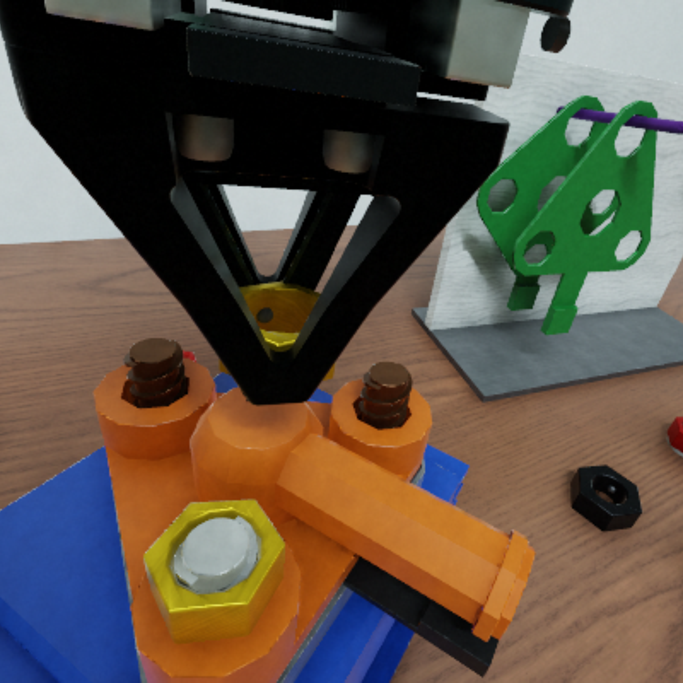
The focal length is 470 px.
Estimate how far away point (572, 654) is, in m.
0.23
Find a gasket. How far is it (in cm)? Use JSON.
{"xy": [636, 197], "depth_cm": 34.3}
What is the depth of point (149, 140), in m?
0.06
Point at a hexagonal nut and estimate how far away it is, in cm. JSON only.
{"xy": [262, 583], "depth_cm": 11.6}
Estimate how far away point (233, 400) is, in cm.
16.6
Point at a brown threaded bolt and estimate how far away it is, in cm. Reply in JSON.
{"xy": [383, 379], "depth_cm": 18.5}
